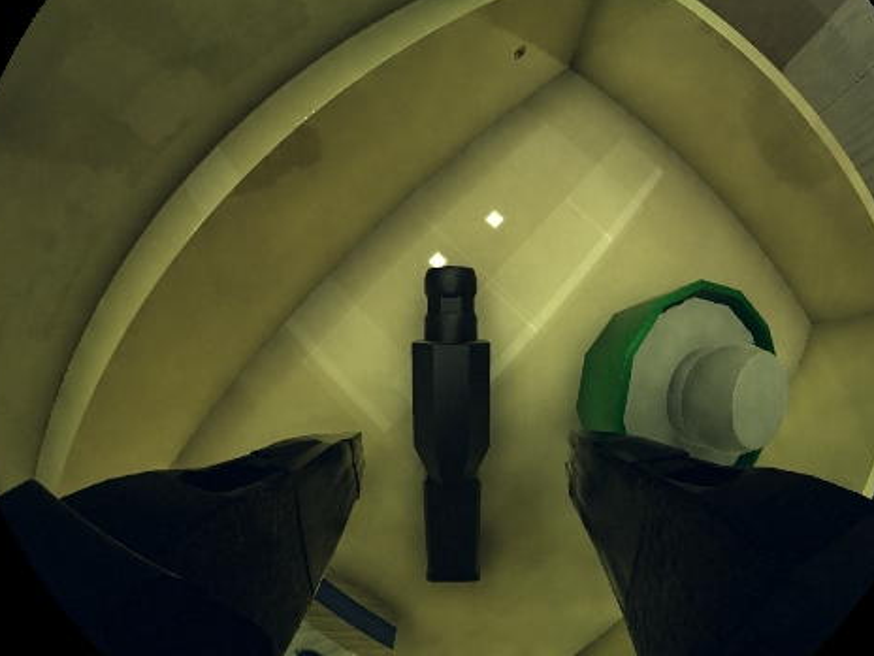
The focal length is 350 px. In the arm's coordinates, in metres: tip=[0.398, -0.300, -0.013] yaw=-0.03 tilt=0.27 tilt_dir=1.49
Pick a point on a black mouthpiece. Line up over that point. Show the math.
Black mouthpiece: pixel (447, 521)
Spot straight below the gripper: (462, 435)
Error right in the image ≈ -0.004 m
Error up in the image ≈ -0.028 m
Image right, in the arm's axes = (cos(yaw), sin(yaw)) = (cos(-0.03), sin(-0.03)) = (1.000, -0.030)
Image up, in the arm's axes = (-sin(yaw), cos(yaw)) = (0.030, 1.000)
Move = error right * image right + error up * image up = -0.004 * (1.000, -0.030) + (-0.028) * (0.030, 1.000) = (-0.005, -0.028) m
Target = tip + move = (0.398, -0.300) + (-0.005, -0.028) = (0.393, -0.328) m
Length of the move = sqrt((-0.005)^2 + (-0.028)^2) = 0.028 m
Lined up to begin with (within 0.02 m)? 0.028 >= 0.02, so no
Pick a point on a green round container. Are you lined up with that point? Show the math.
Green round container: pixel (631, 330)
Spot straight below the gripper: (462, 435)
Error right in the image ≈ 0.044 m
Error up in the image ≈ 0.025 m
Image right, in the arm's axes = (cos(yaw), sin(yaw)) = (cos(-0.03), sin(-0.03)) = (1.000, -0.030)
Image up, in the arm's axes = (-sin(yaw), cos(yaw)) = (0.030, 1.000)
Move = error right * image right + error up * image up = 0.044 * (1.000, -0.030) + 0.025 * (0.030, 1.000) = (0.045, 0.024) m
Target = tip + move = (0.398, -0.300) + (0.045, 0.024) = (0.443, -0.276) m
Length of the move = sqrt(0.045^2 + 0.024^2) = 0.051 m
Lined up (within 0.02 m)? 0.051 >= 0.02, so no
